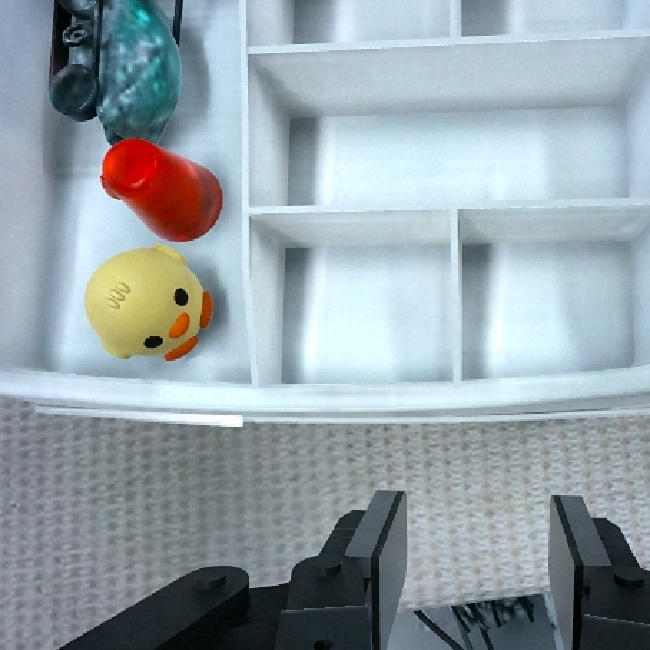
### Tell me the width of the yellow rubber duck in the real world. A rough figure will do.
0.03 meters

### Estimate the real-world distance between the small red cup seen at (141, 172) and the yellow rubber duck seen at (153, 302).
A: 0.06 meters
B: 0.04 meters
B: 0.04 meters

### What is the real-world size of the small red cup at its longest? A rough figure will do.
0.04 meters

